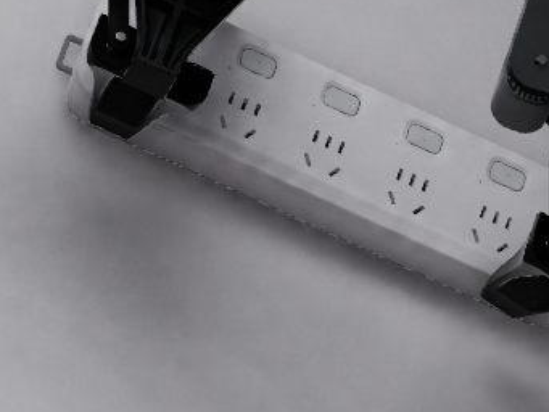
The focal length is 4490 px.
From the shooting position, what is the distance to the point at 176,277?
2009mm

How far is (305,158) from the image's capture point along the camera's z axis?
203.0cm

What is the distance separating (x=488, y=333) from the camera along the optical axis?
205.0cm

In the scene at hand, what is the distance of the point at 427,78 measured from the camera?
211.5cm

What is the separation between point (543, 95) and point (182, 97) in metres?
0.157

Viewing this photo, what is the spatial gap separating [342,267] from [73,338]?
0.140m

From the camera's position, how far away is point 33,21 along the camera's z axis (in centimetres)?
205.6

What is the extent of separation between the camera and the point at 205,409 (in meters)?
1.978

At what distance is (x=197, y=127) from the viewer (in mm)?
2020

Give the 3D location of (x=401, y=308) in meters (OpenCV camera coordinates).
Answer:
(0.058, 0.046, 2.041)

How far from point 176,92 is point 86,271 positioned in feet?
0.343

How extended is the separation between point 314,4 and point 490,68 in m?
0.090

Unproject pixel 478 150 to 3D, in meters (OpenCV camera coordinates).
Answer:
(0.094, -0.026, 2.065)

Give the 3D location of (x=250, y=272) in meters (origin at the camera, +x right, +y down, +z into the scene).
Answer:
(-0.011, 0.030, 2.024)

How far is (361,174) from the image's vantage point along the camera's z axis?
203.6 cm

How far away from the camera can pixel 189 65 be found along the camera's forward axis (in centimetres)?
194.8
